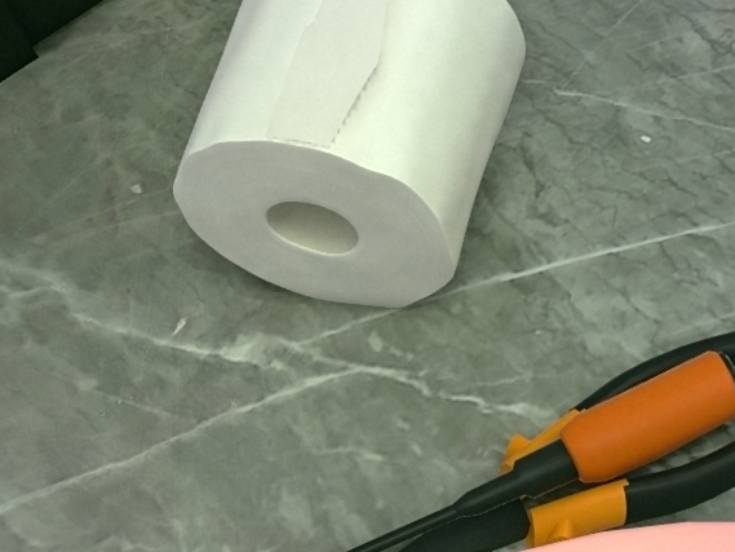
point x=457, y=40 observed depth: 66.2 cm
point x=607, y=367 depth (from camera): 67.0 cm
point x=169, y=432 depth from viewpoint: 70.5 cm
lens-to-white paper towel roll at x=392, y=131 distance: 63.4 cm
